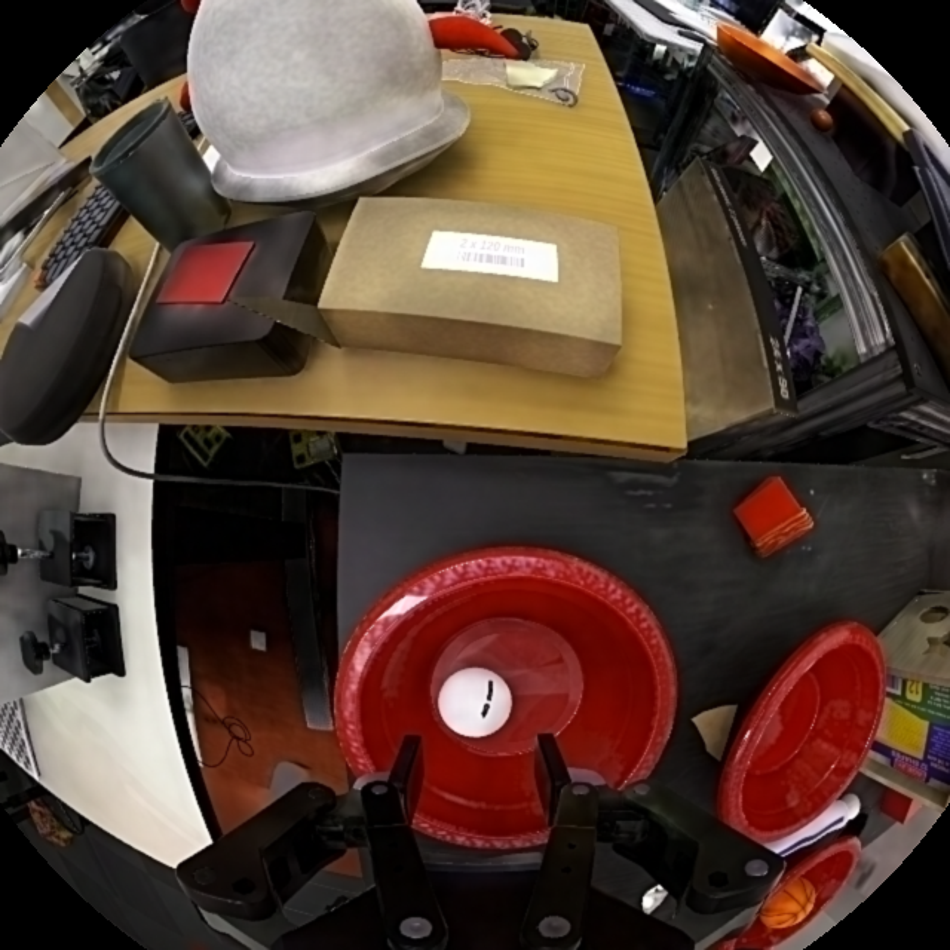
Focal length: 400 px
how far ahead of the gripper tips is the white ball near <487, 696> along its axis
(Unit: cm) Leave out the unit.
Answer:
4.2
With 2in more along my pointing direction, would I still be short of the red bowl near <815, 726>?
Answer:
Yes.
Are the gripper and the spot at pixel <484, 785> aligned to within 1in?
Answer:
No.
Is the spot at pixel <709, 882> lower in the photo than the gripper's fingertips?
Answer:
Yes.
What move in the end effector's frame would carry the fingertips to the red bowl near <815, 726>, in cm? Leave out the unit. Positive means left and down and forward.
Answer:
-28.3, 8.7, 7.2
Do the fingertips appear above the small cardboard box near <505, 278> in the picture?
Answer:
No.
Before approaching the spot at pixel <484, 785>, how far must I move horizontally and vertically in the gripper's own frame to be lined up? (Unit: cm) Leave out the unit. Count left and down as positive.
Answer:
-0.4, 6.1
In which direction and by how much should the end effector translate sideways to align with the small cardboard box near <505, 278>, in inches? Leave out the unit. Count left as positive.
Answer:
-0.5
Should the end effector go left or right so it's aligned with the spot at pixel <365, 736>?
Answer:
left
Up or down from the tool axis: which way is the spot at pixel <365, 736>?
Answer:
down
